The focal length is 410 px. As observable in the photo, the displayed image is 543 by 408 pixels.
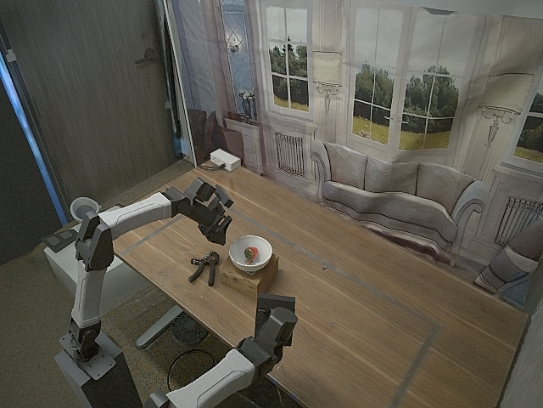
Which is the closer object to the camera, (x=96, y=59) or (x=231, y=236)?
(x=231, y=236)

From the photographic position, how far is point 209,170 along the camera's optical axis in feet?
6.423

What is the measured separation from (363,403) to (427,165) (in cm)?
78.6

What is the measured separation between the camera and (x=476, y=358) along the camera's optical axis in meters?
1.248

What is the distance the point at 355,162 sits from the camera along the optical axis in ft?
5.007

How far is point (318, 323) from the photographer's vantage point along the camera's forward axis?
1.324 metres

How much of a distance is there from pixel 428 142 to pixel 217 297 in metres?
0.869

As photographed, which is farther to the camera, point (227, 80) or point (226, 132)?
point (226, 132)

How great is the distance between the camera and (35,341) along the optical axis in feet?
7.170

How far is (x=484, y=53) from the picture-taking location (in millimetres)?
1082

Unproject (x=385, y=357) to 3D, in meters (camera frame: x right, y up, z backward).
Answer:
(0.349, -0.468, -1.240)

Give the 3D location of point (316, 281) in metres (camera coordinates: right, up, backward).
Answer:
(0.160, -0.279, -1.456)

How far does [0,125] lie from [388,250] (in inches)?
85.64

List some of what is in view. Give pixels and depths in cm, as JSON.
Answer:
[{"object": "black hand grip trainer", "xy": [213, 263], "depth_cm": 148.0}, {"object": "white bowl", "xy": [262, 258], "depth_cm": 138.1}, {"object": "white box", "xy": [220, 155], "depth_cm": 198.1}]

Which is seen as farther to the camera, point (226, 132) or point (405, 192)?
point (226, 132)

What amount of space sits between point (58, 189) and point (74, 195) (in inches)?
5.16

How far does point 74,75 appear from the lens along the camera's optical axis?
250.3cm

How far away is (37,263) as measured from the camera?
259.8 cm
